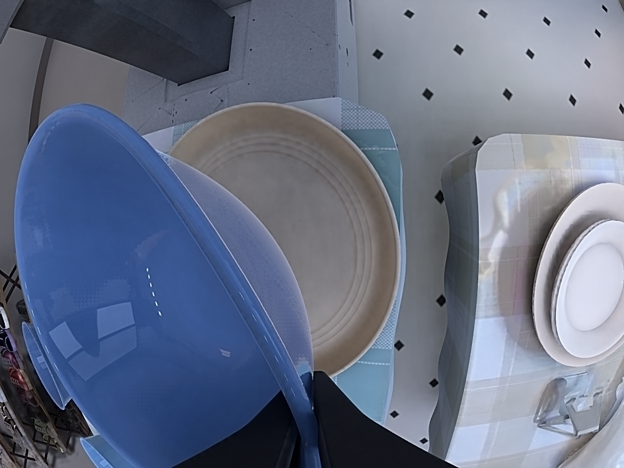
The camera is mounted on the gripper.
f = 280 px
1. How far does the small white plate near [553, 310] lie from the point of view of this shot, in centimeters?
Roughly 17.9cm.
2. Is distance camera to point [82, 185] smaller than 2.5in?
no
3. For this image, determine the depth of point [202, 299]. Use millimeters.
It's roughly 149mm from the lens.
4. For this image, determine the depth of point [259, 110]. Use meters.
Approximately 0.165m.
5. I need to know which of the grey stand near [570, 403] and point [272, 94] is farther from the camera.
The more distant is point [272, 94].
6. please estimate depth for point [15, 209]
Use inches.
The camera is 3.0in from point [15, 209].
